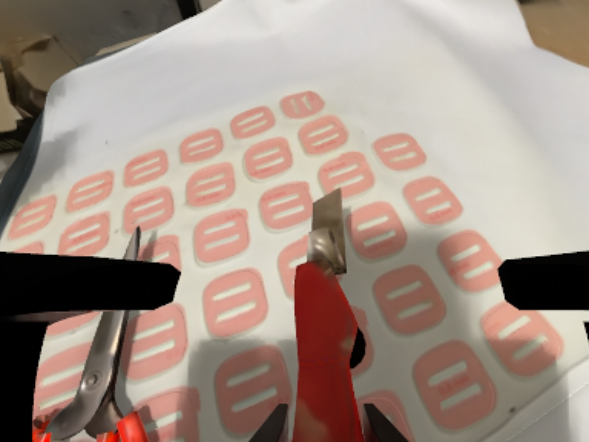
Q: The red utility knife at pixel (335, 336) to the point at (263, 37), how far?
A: 37.1 centimetres
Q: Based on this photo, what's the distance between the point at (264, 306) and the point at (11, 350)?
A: 15.9 centimetres
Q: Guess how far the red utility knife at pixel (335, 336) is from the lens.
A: 9.4 centimetres
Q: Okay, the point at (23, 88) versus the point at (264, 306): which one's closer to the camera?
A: the point at (264, 306)
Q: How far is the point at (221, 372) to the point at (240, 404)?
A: 2.0 centimetres
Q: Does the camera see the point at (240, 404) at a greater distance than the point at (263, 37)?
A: no
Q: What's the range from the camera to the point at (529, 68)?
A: 24.4 centimetres
